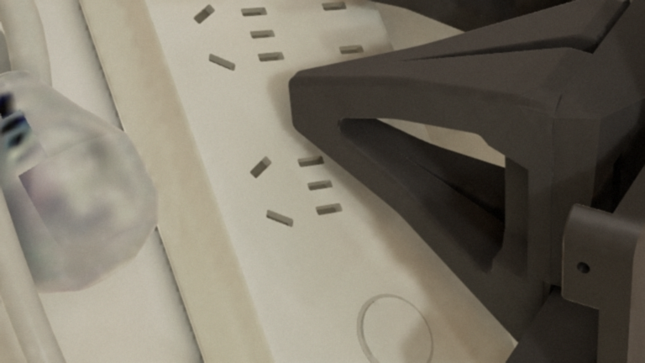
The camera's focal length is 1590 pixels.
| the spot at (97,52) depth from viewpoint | 0.401 m |
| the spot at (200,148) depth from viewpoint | 0.365 m |
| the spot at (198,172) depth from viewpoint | 0.365 m |
